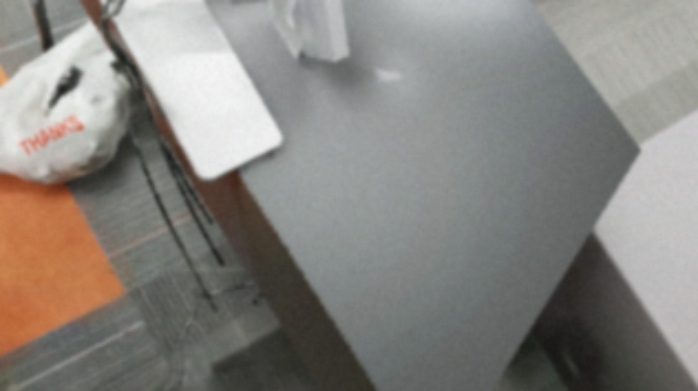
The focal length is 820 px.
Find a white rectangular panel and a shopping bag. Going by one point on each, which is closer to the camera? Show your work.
White rectangular panel: at (177, 74), depth ≈ 94.2 cm
Shopping bag: at (47, 120), depth ≈ 145.9 cm
Comparison: 94.2 < 145.9
Closer: white rectangular panel
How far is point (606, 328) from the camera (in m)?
1.524
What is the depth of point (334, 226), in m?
0.942
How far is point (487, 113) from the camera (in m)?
1.039
